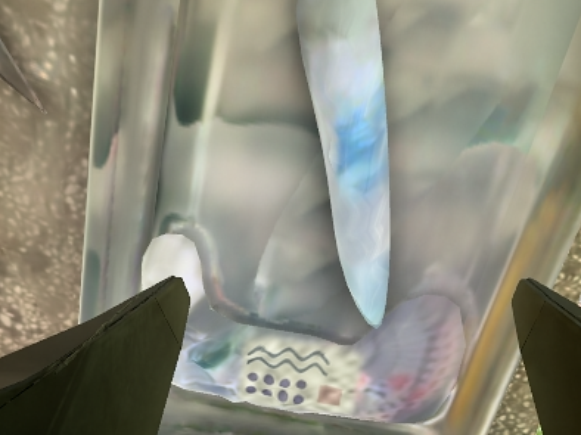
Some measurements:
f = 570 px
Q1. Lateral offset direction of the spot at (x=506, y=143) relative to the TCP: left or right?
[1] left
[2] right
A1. 2

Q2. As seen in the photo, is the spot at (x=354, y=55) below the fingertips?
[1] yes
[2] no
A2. 2

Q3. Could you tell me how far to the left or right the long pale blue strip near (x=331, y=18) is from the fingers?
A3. Left by 0.8 cm

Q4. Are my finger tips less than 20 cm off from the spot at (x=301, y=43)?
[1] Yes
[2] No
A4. 1

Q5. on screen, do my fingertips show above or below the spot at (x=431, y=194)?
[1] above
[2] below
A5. 2

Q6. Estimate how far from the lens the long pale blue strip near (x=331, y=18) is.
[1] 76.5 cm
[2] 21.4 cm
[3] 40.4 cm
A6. 2

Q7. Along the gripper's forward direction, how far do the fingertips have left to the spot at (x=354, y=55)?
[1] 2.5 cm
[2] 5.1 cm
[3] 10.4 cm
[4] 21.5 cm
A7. 3

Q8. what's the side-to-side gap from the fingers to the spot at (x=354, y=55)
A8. Right by 0.1 cm

